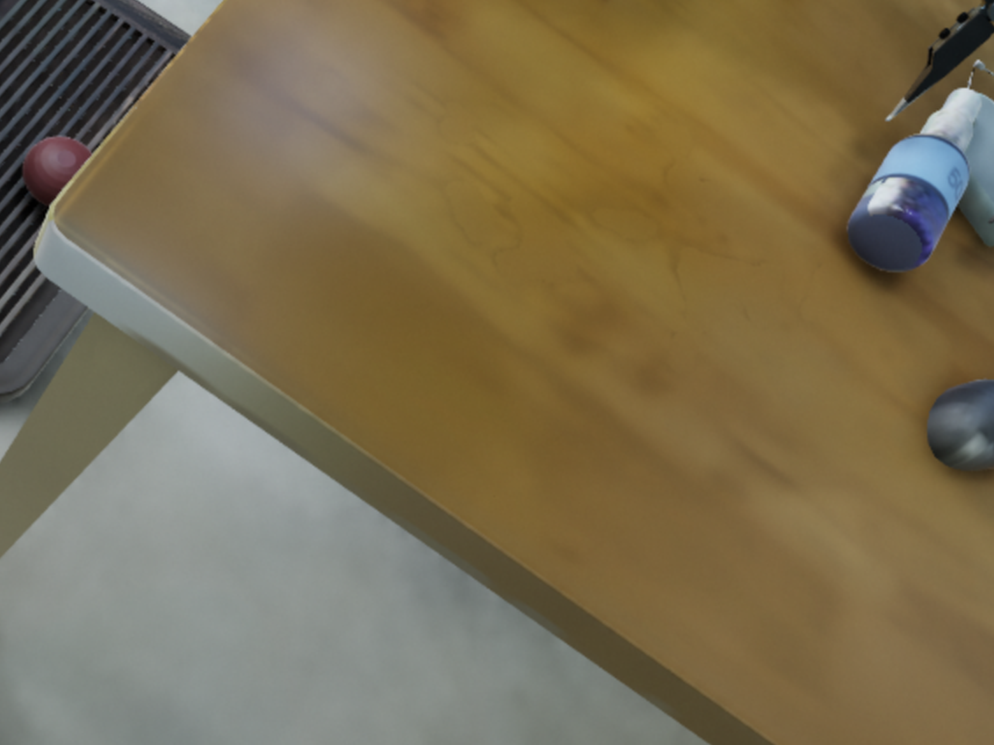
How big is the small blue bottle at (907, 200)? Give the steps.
Actual size ≈ 7.2 cm
Edges: (874, 266), (942, 135)
Size in pixels = √((942 − 874)² + (266 − 135)²) = 148 px
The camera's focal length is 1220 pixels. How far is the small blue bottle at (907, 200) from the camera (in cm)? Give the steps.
Distance from the camera = focal length × actual size ÷ size in pixels = 1220 × 7.2 ÷ 148 = 59.4 cm
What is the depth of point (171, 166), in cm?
44.1
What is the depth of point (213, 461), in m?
1.192
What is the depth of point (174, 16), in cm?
138.0
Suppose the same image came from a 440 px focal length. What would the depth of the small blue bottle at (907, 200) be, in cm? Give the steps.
Distance from the camera = focal length × actual size ÷ size in pixels = 440 × 7.2 ÷ 148 = 21.4 cm
